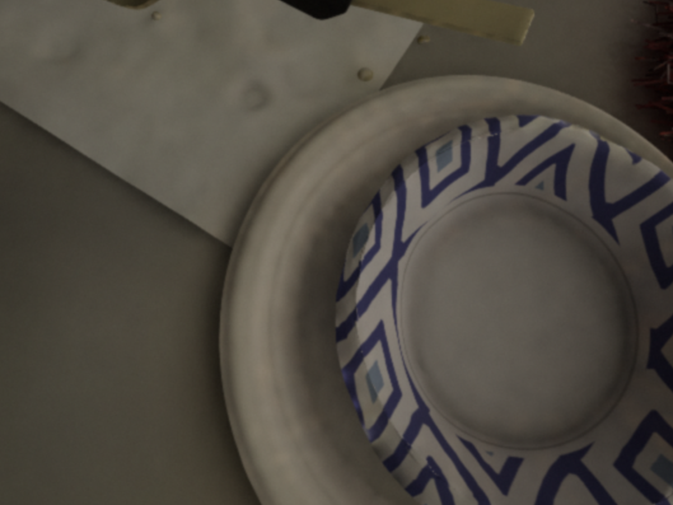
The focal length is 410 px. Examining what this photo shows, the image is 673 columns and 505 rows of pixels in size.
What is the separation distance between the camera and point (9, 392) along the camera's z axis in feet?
0.592

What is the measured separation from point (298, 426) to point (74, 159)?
0.518ft

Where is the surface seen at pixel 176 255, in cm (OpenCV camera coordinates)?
(-6.7, -0.2, 19.0)

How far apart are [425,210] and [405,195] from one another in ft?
0.051

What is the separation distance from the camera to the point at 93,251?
19.2 cm

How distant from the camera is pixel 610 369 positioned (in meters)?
0.167

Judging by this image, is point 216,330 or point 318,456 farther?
point 216,330

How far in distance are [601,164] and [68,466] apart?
0.236 m

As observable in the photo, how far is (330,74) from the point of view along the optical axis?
20.8 centimetres

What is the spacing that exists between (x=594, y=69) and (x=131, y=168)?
0.804 feet

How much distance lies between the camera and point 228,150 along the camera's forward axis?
197 mm

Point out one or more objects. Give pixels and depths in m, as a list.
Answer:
- paper bowl (622, 351): 0.168 m

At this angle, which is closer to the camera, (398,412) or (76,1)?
(398,412)

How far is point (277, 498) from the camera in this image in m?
0.150

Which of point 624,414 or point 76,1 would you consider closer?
point 624,414

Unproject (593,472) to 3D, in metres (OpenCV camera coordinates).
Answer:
(0.092, 0.075, 0.143)

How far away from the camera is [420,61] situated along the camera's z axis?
0.688ft

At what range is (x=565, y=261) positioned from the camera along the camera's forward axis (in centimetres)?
17.9
